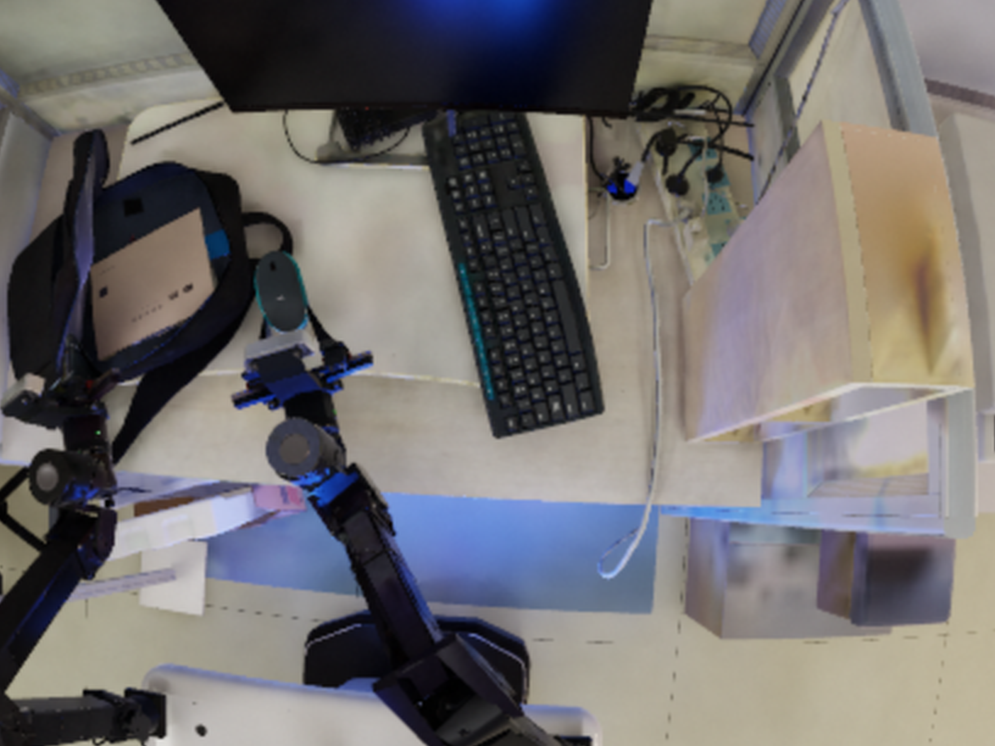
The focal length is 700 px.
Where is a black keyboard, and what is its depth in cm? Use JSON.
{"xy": [523, 369], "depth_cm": 87.6}
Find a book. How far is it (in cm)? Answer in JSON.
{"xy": [179, 269], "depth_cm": 92.3}
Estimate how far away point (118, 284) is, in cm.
95.0
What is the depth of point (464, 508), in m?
1.69
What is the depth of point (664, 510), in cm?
156.7
